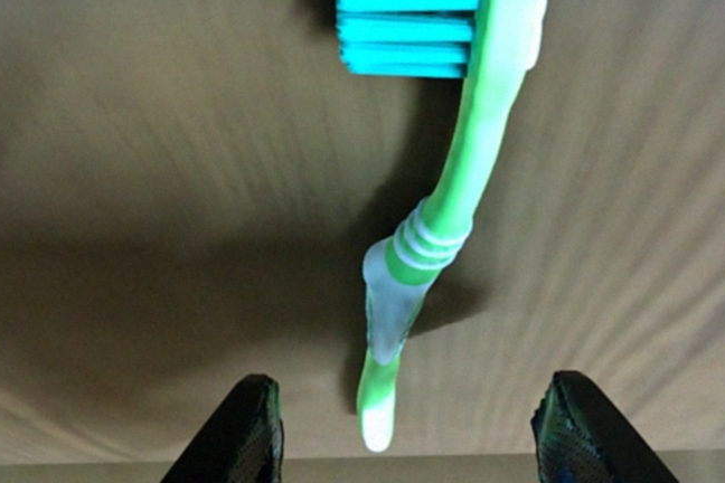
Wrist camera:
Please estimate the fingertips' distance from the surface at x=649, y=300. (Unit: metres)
Something like 0.054 m.

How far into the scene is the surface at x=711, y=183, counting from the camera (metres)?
Roughly 0.092 m from the viewpoint.

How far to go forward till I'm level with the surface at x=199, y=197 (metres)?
Roughly 0.007 m.

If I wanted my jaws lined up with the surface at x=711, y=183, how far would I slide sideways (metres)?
Maybe 0.044 m right.

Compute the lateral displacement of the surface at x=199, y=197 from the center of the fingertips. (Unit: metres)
Roughly 0.033 m left.

